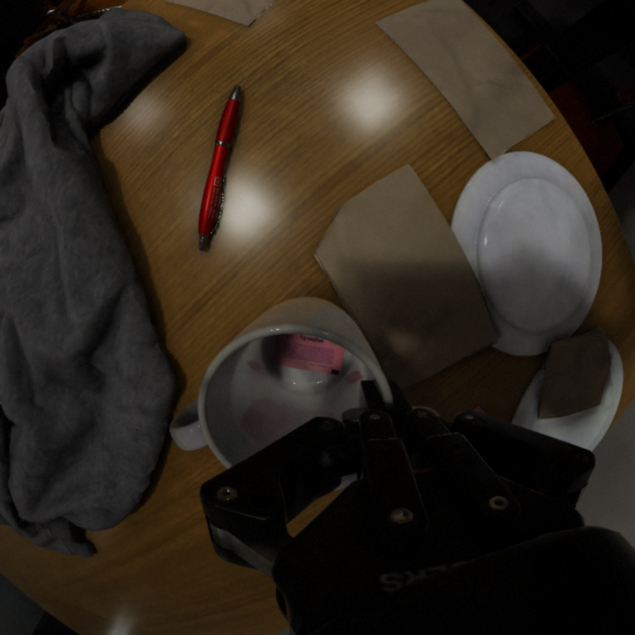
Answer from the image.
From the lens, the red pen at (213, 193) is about 222 mm away.
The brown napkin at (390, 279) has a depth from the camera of 247 mm.
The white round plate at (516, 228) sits 230 mm from the camera.
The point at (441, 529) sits 64 mm from the camera.
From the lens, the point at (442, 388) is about 271 mm away.
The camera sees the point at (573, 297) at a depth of 243 mm.
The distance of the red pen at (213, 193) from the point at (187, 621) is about 669 mm.
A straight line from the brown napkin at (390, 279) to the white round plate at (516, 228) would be 118 mm long.
